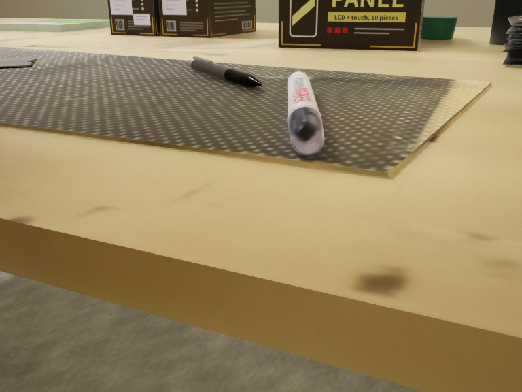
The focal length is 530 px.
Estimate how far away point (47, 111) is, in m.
0.307
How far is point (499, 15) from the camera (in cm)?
69.8
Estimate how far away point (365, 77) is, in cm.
42.4
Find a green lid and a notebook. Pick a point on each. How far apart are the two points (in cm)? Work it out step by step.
Green lid: pixel (443, 26), depth ≈ 77.2 cm
Notebook: pixel (41, 26), depth ≈ 99.0 cm
Gap across the image ≈ 68.5 cm
Depth gap = 99.0 − 77.2 = 21.8 cm
Total distance = √(gap across the image² + depth gap²) = √(68.5² + 21.8²) = 71.9 cm
